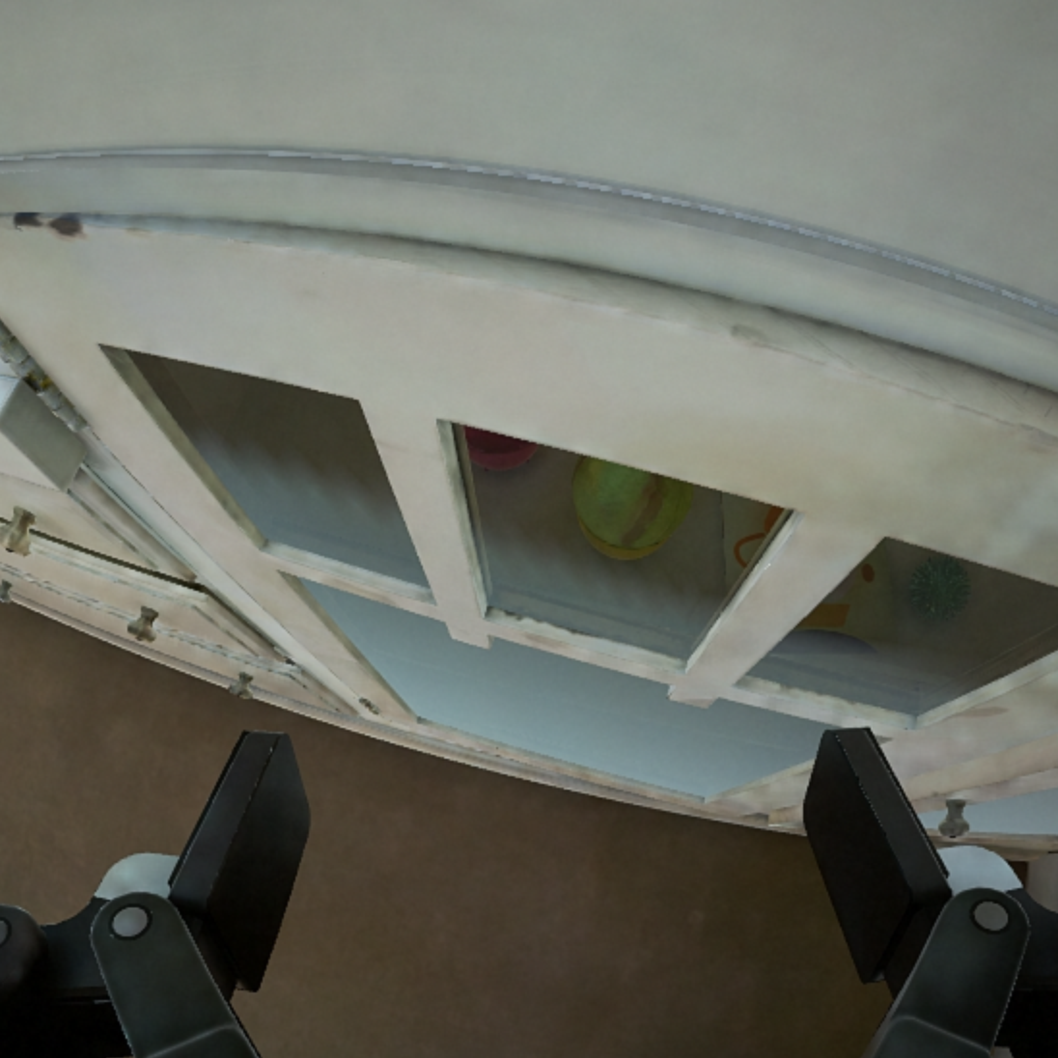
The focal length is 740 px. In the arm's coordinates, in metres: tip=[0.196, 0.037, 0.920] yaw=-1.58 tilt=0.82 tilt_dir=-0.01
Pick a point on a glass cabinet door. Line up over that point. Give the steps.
Glass cabinet door: pixel (863, 497)
Where the gripper would land: (545, 828)
Gap right in the image ≈ 0.078 m
Gap up in the image ≈ 0.061 m
Image right, in the arm's axes = (cos(yaw), sin(yaw)) = (cos(-1.58), sin(-1.58)) = (-0.009, -1.000)
Image up, in the arm's axes = (-sin(yaw), cos(yaw)) = (1.000, -0.009)
Move = gap right * image right + gap up * image up = 0.078 * (-0.009, -1.000) + 0.061 * (1.000, -0.009) = (0.060, -0.079) m
New position = tip + move = (0.196, 0.037) + (0.060, -0.079) = (0.256, -0.042) m
Distance to move = sqrt(0.060^2 + (-0.079)^2) = 0.099 m
Lined up before the move (within 0.02 m)? 0.099 >= 0.02, so no
